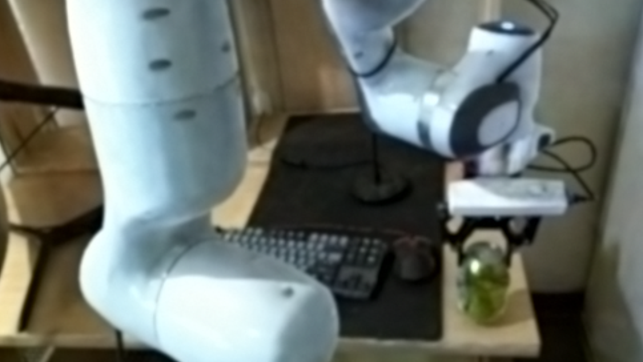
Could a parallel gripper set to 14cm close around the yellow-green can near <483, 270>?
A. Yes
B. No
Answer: A
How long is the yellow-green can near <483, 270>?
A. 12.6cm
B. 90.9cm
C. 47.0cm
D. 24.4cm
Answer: A
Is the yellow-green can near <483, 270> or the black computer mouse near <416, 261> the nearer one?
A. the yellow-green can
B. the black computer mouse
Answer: A
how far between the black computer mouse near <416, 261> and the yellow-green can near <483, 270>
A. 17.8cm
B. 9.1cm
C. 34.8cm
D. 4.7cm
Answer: A
